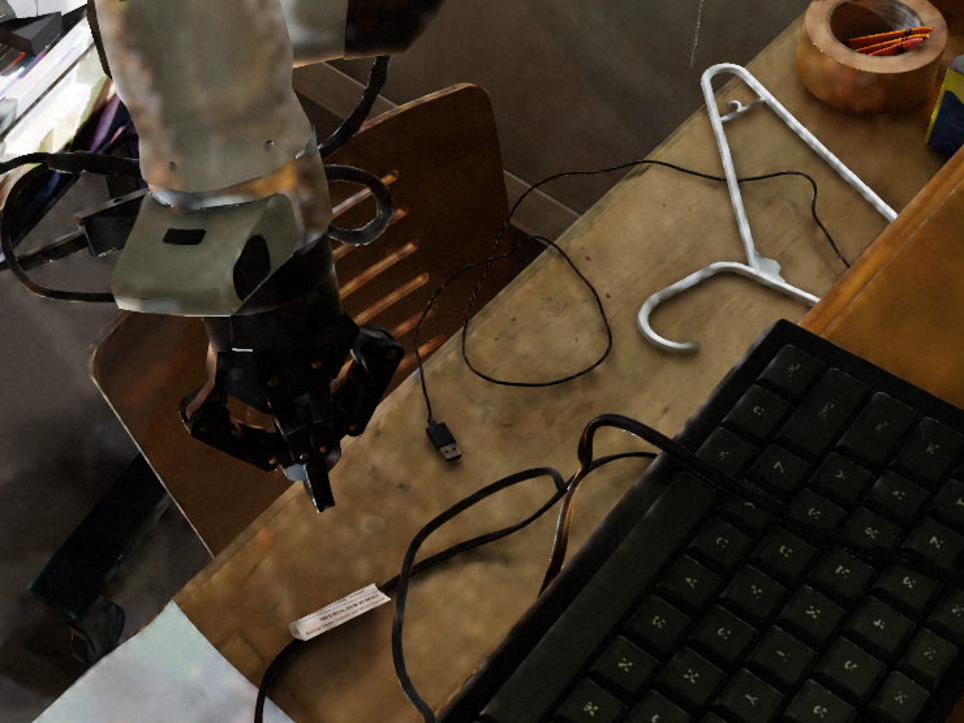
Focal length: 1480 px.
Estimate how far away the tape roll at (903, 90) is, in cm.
119.9
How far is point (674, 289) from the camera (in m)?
1.143
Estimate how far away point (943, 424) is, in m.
0.539
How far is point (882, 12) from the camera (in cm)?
129.3
